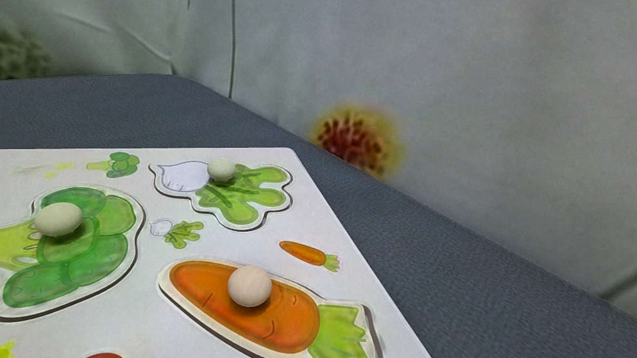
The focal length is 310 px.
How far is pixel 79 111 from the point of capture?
0.674 feet

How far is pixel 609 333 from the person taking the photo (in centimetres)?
13.4

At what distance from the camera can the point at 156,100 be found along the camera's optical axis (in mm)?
251

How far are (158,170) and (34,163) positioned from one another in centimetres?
5.6

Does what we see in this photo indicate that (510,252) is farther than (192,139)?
No

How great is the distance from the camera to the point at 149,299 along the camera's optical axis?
9.1 centimetres

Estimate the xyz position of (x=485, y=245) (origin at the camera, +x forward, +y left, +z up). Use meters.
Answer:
(0.167, -0.083, -0.034)

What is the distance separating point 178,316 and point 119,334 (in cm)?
1.6

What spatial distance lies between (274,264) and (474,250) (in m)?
0.103

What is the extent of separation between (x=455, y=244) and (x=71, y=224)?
0.546 feet

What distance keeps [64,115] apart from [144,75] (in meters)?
0.124

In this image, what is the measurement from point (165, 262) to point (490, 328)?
0.120 meters

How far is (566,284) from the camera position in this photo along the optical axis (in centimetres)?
15.4

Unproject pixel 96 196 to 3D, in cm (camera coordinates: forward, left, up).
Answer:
(12.2, 9.5, -0.8)

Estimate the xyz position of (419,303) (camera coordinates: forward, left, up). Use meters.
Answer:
(0.125, -0.038, -0.048)

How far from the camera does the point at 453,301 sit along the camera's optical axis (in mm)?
129

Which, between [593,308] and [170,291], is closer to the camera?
[170,291]

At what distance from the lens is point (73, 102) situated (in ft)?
0.710

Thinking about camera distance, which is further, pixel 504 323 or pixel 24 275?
pixel 504 323

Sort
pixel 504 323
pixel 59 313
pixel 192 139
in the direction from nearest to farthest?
pixel 59 313, pixel 504 323, pixel 192 139

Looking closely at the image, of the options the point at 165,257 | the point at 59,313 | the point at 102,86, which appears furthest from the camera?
the point at 102,86

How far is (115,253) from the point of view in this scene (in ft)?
0.332

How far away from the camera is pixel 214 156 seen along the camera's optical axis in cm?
17.0
